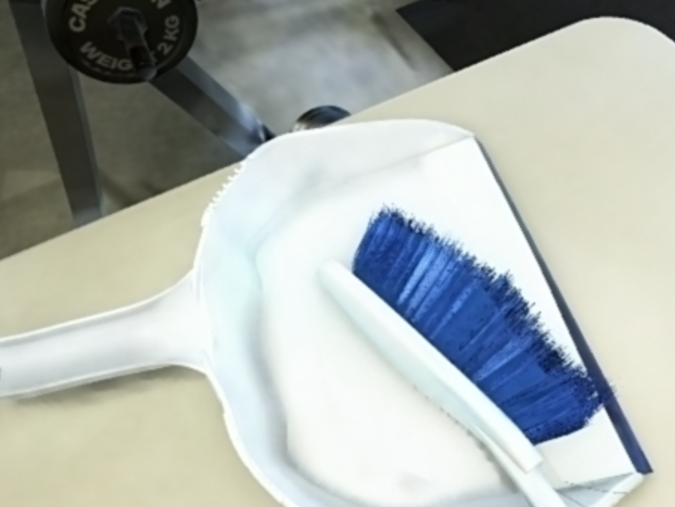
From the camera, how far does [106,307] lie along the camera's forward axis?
14.05 inches

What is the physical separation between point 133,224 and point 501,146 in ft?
0.866

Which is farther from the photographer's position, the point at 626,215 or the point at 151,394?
the point at 626,215

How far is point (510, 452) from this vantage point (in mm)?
248

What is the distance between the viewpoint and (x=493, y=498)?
0.899 ft

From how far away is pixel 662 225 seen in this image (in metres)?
0.355

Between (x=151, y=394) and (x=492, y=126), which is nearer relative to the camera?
(x=151, y=394)

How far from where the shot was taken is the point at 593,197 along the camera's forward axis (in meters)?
0.369

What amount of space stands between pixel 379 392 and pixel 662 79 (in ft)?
1.036

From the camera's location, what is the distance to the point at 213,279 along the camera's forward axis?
0.310 m

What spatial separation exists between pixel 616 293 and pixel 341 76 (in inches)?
58.35

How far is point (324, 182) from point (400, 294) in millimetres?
111

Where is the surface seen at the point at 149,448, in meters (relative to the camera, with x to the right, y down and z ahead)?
(-0.103, 0.105, 0.311)

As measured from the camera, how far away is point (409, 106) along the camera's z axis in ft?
1.392

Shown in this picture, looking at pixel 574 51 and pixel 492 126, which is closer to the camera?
pixel 492 126

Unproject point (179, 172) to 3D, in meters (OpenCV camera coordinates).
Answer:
(-0.443, -0.230, 1.549)

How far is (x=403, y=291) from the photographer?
0.988ft

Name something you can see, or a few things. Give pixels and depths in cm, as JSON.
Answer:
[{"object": "blue hand brush", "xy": [416, 303], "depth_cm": 29.9}]
